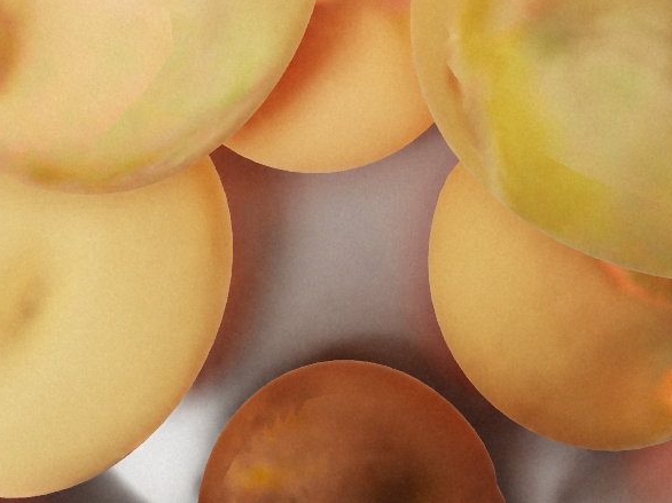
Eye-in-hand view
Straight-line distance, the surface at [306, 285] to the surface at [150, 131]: 101 mm.
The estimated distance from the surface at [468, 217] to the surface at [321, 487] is 67 mm.
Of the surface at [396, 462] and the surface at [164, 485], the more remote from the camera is the surface at [164, 485].
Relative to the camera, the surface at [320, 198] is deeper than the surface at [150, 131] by 95 mm.
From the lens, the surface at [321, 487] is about 188 mm away.
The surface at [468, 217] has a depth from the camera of 185 mm.
